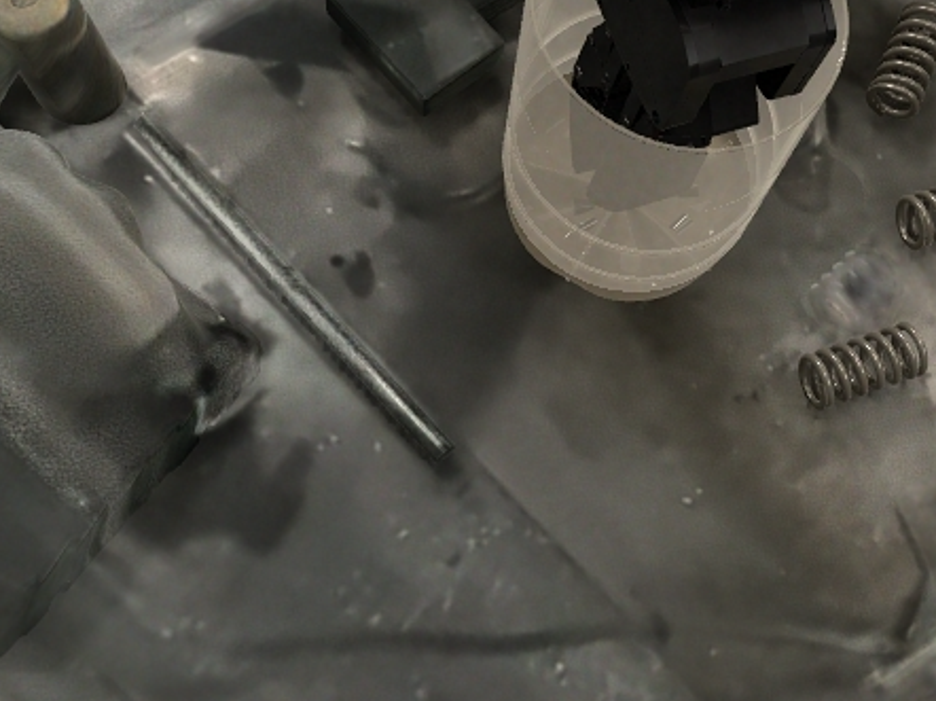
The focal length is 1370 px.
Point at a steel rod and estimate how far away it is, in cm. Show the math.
Location: (394, 390)
Endpoints: (139, 115), (446, 455)
Size in pixels = √((446 − 139)² + (455 − 115)²) = 458 px
Physical size ≈ 19.7 cm
Depth = focal length × physical size ÷ size in pixels = 1370 × 19.7 ÷ 458 = 58.9 cm
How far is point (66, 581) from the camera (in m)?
0.534
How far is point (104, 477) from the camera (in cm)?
52.9
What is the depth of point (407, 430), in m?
0.571
